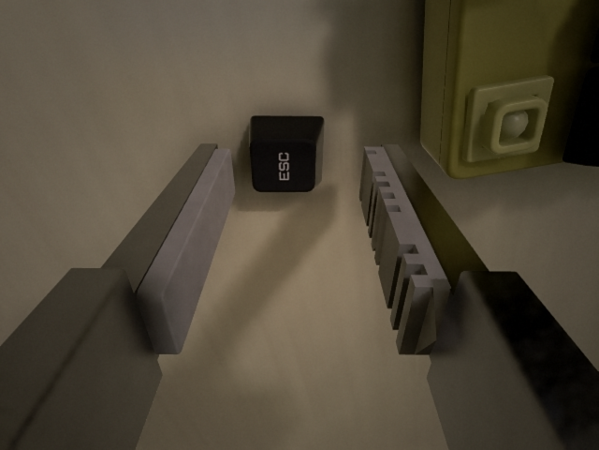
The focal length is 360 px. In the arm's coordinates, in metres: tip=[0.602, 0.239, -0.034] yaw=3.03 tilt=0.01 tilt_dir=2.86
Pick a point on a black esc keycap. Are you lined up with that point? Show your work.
Black esc keycap: pixel (273, 151)
Where the gripper would land: (299, 160)
Error right in the image ≈ -0.005 m
Error up in the image ≈ 0.002 m
Image right, in the arm's axes = (cos(yaw), sin(yaw)) = (cos(3.03), sin(3.03)) = (-0.994, 0.111)
Image up, in the arm's axes = (-sin(yaw), cos(yaw)) = (-0.111, -0.994)
Move = error right × image right + error up × image up = -0.005 × (-0.994, 0.111) + 0.002 × (-0.111, -0.994) = (0.005, -0.003) m
Goal = tip + move = (0.602, 0.239) + (0.005, -0.003) = (0.607, 0.236) m
Length of the move = √(0.005² + (-0.003)²) = 0.006 m
Lined up (within 0.02 m)? 0.006 < 0.02, so yes
